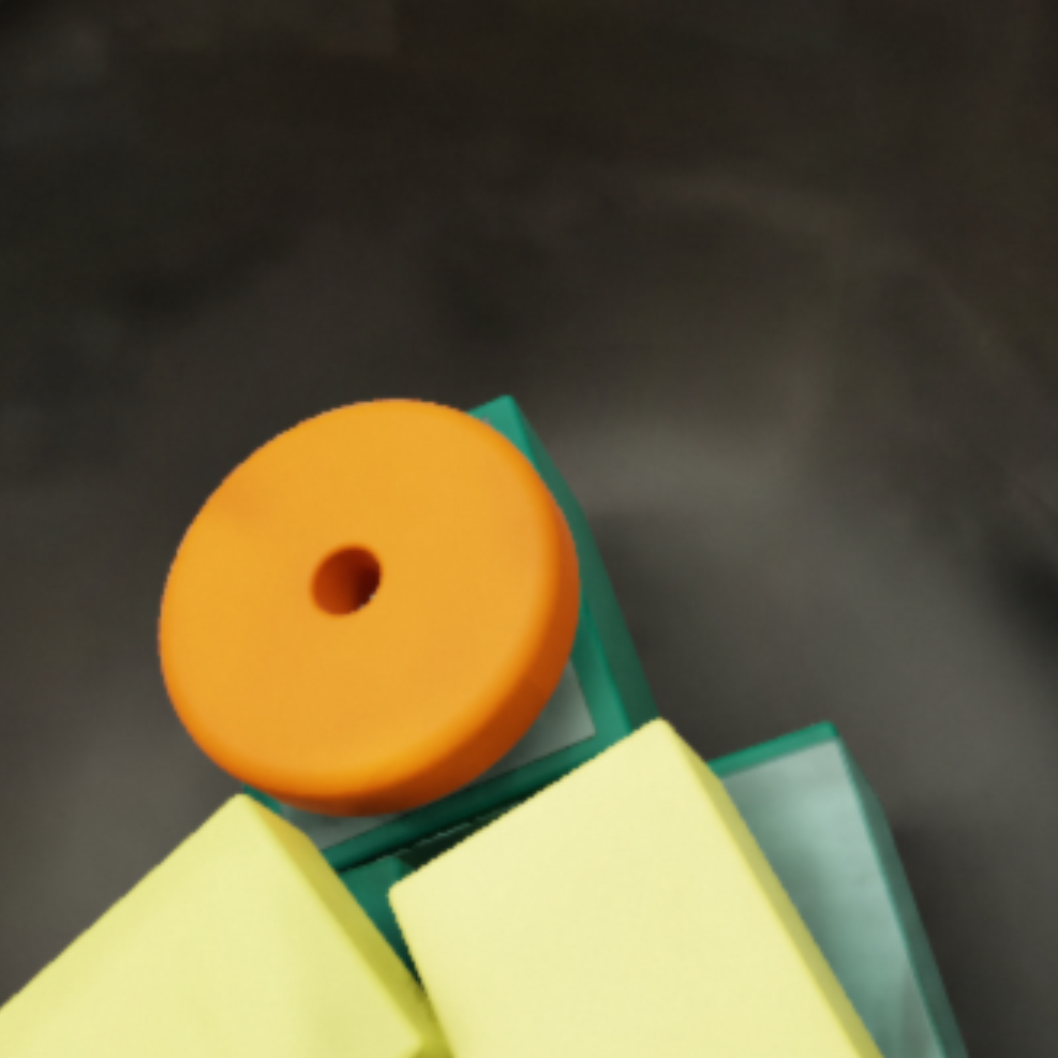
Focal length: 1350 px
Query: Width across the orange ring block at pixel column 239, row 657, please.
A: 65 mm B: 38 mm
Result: B
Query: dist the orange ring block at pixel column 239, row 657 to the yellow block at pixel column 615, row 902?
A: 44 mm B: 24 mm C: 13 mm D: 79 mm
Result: A
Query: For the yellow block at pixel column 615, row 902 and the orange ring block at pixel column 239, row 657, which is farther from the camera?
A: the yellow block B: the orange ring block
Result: B
